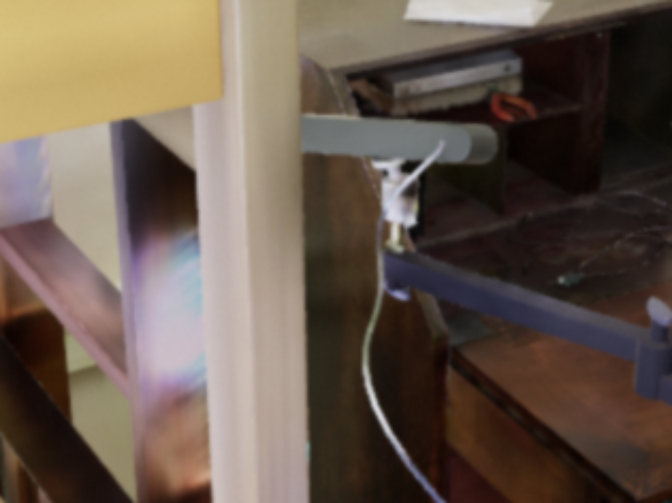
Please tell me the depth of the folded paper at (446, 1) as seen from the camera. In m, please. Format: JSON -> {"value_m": 2.28}
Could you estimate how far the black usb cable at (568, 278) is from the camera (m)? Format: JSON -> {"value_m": 2.13}
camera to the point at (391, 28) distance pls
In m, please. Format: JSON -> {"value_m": 2.20}
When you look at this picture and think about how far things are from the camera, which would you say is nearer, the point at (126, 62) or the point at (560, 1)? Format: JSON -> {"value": "point at (126, 62)"}
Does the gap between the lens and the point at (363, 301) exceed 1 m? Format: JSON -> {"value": true}
